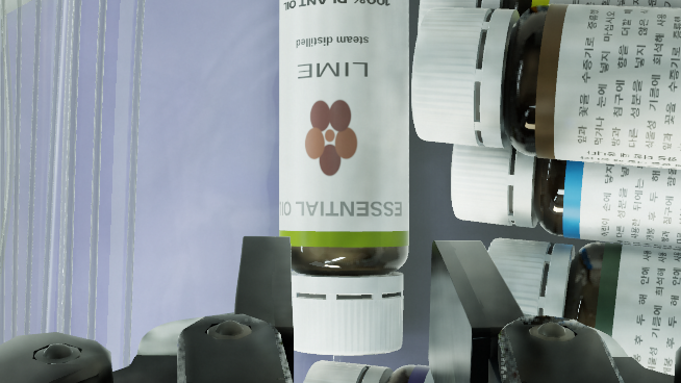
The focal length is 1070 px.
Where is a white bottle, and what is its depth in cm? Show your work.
Location: (366, 187)
Edge pixels: (279, 93), (408, 93)
Size in the image = 408 − 279 = 129 px
True size ≈ 2.3 cm
Depth = focal length × true size / size in the image = 1070 × 2.3 / 129 = 19.1 cm
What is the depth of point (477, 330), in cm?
13.0
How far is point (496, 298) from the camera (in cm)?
14.0
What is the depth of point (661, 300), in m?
0.168
